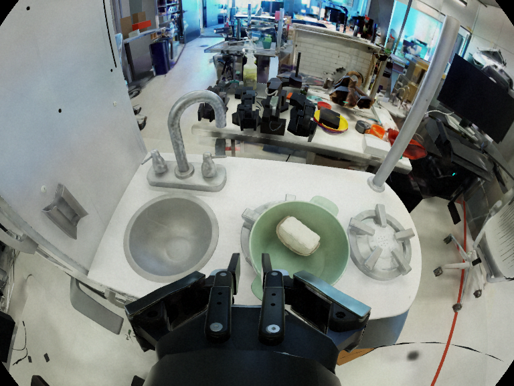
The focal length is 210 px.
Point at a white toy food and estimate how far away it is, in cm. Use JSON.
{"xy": [287, 234], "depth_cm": 25.3}
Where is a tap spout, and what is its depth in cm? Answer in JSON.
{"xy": [221, 118], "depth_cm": 33.0}
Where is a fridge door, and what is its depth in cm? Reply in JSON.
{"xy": [30, 240], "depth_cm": 15.9}
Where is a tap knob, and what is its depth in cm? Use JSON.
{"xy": [155, 154], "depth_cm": 33.9}
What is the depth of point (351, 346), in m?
0.088
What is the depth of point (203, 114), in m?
0.933
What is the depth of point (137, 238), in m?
0.322
